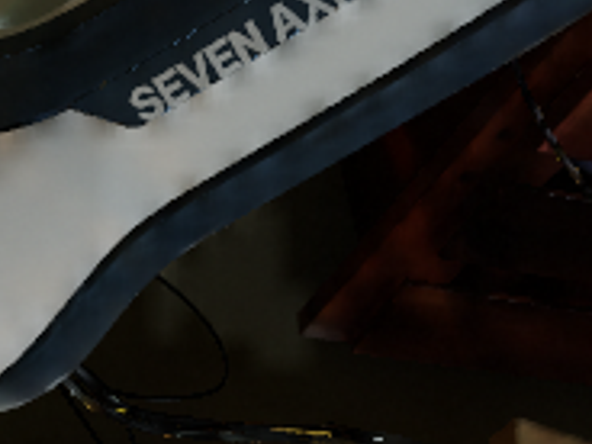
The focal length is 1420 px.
> Can you tell how much farther the camera is from point (445,220) than from point (127,159) (centimeters)? Roughly is fine. Just the number.
137
> what depth is point (336,349) at
In centimeters, please. Roughly is fine. Just the number.
187
> Tell me the distance between the camera and point (384,185). In centimeters, please. Roughly is fine. Just the number.
190
> Give me the range from the camera to point (390,419). In centimeters, please. Roughly is fine. Just the number.
184
> Camera-to-point (281,345) range (centimeters)? Roughly is fine. Just the number.
183
> What distance separates point (262,294) from the camera (centimeters)? Roughly is fine. Just the number.
187
